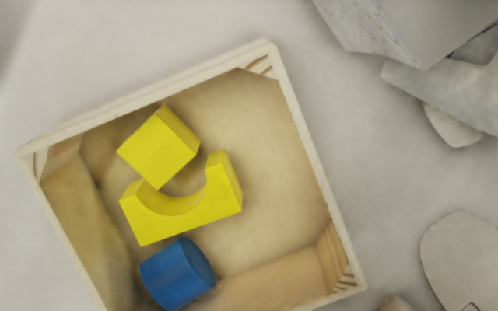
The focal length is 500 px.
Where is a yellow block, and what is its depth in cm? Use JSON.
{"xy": [152, 218], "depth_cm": 27.2}
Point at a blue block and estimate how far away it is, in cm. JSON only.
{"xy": [170, 279], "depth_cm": 28.4}
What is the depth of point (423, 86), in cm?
24.7
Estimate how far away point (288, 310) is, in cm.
25.5
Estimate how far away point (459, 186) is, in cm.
30.3
